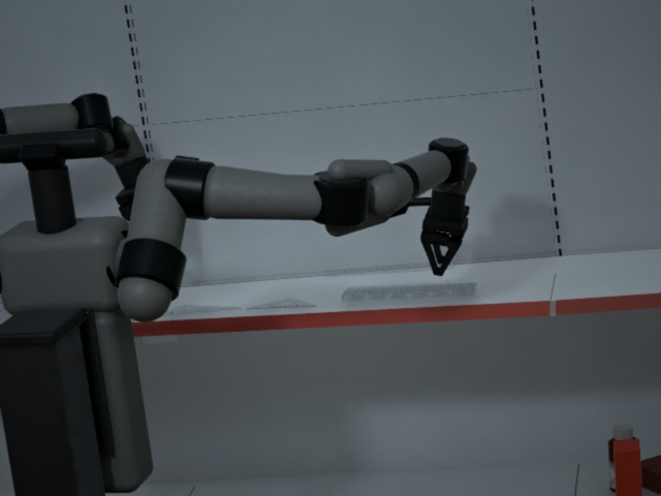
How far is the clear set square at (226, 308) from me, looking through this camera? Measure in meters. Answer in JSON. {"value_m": 3.6}
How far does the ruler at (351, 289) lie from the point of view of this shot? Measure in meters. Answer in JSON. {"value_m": 3.6}
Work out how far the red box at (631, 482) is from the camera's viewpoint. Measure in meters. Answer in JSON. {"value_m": 3.5}
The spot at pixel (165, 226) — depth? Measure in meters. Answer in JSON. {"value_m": 3.1}
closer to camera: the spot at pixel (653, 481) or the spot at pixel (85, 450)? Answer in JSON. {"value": "spot at pixel (85, 450)"}
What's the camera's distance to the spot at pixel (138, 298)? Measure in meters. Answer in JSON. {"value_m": 3.1}
